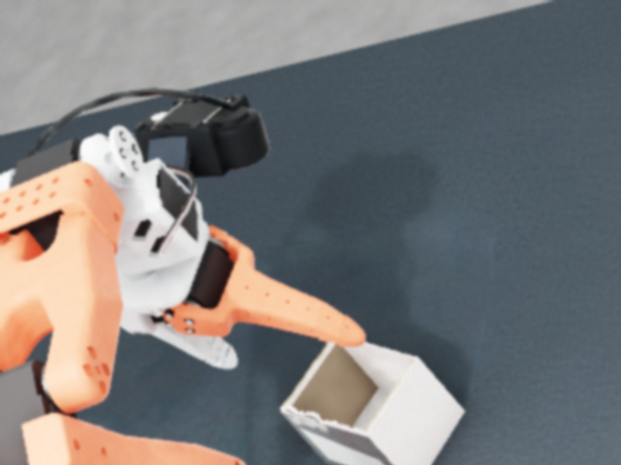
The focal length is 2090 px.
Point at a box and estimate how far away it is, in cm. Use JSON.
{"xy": [369, 389], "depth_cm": 108.8}
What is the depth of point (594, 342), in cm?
104.8
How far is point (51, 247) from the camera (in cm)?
86.6
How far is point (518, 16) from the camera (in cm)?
123.8
